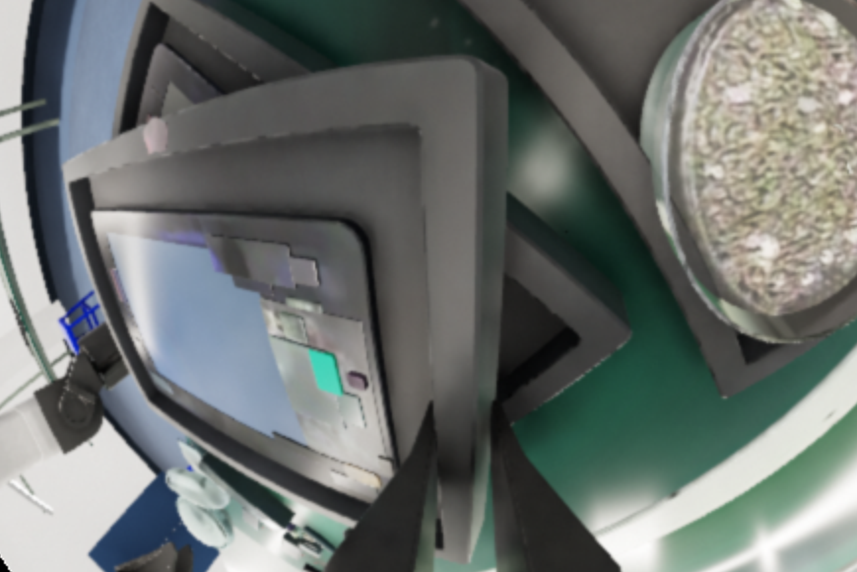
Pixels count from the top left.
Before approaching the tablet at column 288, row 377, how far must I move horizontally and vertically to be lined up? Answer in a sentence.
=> Move 7.4 centimetres left and 0.4 centimetres up to align with the tablet at column 288, row 377.
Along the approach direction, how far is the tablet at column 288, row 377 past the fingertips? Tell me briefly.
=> Approx. 1.2 centimetres.
